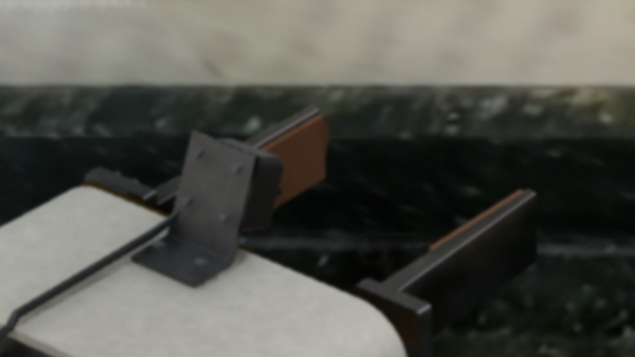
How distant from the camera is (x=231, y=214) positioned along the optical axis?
1.279 m

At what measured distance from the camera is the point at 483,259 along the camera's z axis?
1.322 m

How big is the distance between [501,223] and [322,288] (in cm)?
8.1

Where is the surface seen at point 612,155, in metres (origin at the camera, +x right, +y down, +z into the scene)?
(0.101, -0.008, 1.408)

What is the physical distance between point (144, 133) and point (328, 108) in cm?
7.6

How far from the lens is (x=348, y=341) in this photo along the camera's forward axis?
124.9 centimetres

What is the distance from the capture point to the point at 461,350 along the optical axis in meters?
1.485

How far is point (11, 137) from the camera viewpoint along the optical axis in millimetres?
1525

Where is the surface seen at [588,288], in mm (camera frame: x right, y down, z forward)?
(97, 40, 1472)

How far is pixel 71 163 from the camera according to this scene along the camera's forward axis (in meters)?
1.533

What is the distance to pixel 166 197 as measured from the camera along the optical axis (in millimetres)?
1342

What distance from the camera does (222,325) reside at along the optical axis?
1253mm

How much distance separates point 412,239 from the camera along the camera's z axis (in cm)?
151.6

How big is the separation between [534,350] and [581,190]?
0.218 feet

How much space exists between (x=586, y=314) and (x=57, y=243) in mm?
247

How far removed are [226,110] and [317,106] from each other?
0.124 feet

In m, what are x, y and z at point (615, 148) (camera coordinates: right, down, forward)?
(0.102, -0.010, 1.402)
